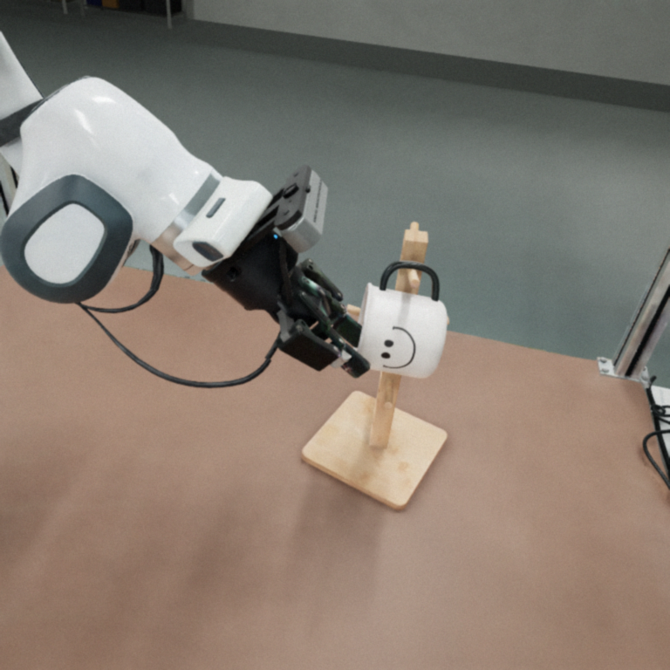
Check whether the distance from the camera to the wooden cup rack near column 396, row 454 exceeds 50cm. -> yes
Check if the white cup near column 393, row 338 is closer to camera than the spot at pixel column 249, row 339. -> yes
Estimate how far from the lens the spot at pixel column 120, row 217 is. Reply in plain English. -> That's 47.6cm.
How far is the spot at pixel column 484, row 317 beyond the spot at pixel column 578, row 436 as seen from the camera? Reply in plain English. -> By about 156.6cm.
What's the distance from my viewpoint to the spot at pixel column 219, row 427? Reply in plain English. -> About 85.8cm.
